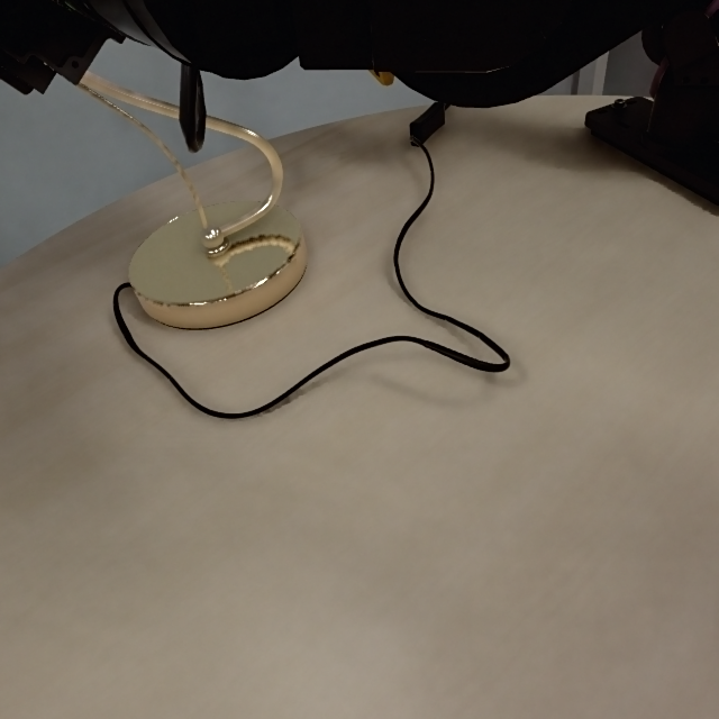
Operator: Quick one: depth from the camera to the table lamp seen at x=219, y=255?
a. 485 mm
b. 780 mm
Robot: a
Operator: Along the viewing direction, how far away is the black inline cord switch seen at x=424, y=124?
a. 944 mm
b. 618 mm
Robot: b
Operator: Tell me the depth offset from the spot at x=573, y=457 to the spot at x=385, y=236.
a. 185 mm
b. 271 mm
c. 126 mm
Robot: a
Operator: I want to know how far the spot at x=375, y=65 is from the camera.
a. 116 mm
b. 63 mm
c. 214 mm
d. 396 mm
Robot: a
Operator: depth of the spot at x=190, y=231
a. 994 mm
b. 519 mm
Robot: b
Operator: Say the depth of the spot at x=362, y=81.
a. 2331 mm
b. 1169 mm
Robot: b
